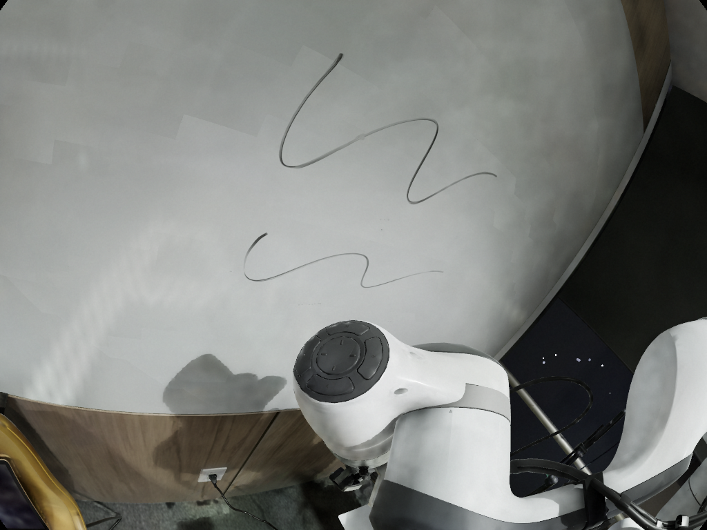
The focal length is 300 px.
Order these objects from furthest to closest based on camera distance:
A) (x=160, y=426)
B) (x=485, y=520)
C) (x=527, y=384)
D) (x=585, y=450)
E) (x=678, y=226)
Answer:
(x=678, y=226) → (x=585, y=450) → (x=160, y=426) → (x=527, y=384) → (x=485, y=520)

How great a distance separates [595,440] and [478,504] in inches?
30.19

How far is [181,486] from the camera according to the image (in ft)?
2.38

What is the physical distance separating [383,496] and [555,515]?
117 mm

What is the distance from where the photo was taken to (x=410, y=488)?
0.490ft

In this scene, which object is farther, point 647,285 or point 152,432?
point 647,285

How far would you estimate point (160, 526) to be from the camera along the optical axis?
0.69 meters

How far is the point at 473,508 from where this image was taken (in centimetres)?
12.7

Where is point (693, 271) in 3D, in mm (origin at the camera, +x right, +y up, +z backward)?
(1294, -25, -607)

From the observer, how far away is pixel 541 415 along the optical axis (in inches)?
40.71

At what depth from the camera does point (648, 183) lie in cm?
78.2

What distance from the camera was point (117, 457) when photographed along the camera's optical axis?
47.7 cm

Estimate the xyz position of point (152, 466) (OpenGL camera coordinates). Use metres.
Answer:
(-0.554, -0.558, -0.565)

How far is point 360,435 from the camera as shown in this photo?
0.638 feet

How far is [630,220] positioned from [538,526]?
131.3 cm

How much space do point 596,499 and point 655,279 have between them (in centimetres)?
121.6

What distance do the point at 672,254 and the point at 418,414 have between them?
4.272ft

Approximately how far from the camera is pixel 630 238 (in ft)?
2.79

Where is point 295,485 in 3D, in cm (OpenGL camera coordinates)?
(-28.9, -109.4, -119.1)

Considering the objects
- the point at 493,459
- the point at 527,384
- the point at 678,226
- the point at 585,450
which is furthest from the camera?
the point at 678,226

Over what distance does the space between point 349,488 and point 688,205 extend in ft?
4.81

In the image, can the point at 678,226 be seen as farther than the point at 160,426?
Yes

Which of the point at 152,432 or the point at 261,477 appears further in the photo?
the point at 261,477
